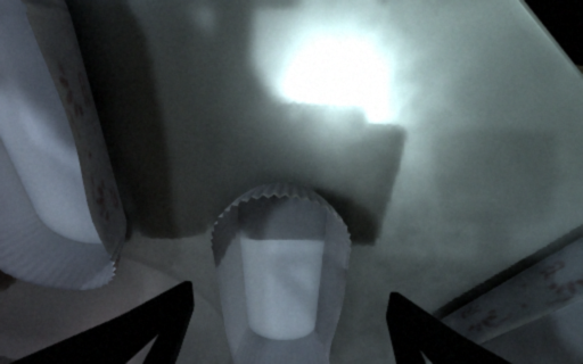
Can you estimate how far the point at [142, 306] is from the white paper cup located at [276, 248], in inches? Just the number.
3.1

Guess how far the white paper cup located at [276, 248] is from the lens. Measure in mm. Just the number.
151

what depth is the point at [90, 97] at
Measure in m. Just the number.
0.108

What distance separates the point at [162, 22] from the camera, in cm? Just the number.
9.8

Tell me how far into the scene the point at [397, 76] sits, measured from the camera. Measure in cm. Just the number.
10.6

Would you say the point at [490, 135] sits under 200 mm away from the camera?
yep

